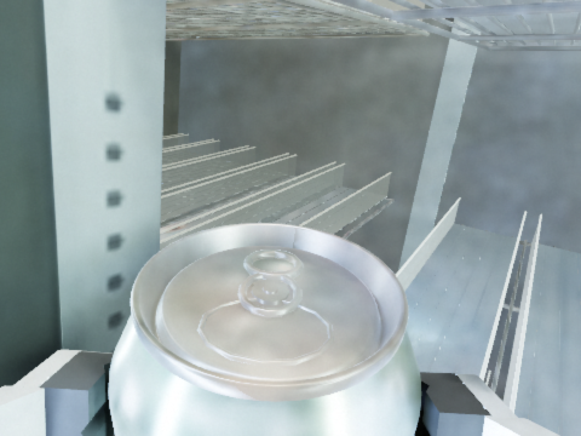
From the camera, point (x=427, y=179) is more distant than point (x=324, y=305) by five hundred thirty-one millimetres.
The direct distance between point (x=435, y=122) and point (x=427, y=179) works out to eighty-nine millimetres.
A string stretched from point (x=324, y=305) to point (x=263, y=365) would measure twenty millimetres.
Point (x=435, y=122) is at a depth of five hundred eighty-five millimetres.
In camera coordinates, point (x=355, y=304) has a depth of seventy-six millimetres.
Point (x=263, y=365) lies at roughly fifty-nine millimetres from the camera.
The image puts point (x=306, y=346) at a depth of sixty-four millimetres.
